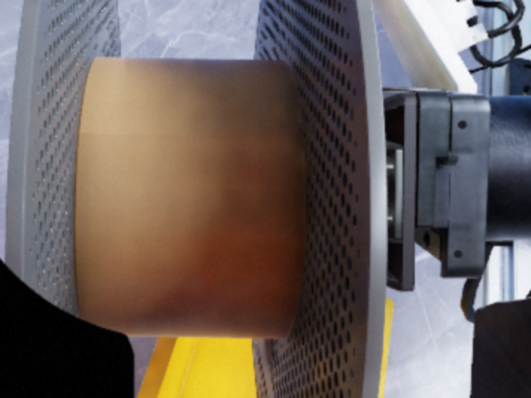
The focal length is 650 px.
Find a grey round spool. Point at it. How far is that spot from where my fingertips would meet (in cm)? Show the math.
Where the fingertips would meet: pixel (148, 360), depth: about 9.1 cm
Grey round spool: pixel (194, 176), depth: about 16.9 cm
Ahead = object depth - fingertip depth = 16.9 - 9.1 = 7.8 cm
Right of the fingertips: about 0.9 cm
Down from the fingertips: about -2.0 cm
Straight-line distance = sqrt(ahead^2 + right^2 + down^2) = sqrt(7.8^2 + 0.9^2 + (-2.0)^2) = 8.1 cm
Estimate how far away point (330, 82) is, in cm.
14.5
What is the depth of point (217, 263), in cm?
17.0
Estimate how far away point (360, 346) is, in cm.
11.8
